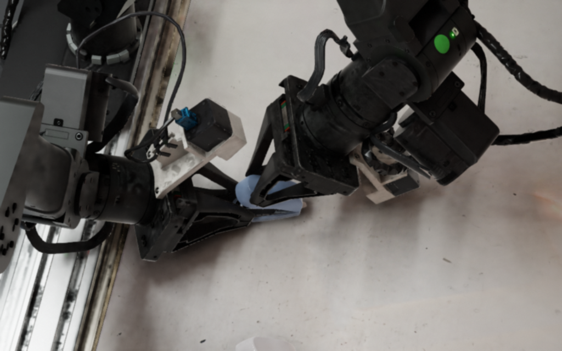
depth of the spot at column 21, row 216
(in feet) About 4 feet from the camera.
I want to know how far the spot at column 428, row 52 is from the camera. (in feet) The depth is 4 feet.
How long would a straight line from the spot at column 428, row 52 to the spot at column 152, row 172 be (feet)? Close to 1 foot.
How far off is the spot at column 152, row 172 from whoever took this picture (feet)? Estimated at 5 feet.
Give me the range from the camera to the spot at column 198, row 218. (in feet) About 5 feet.
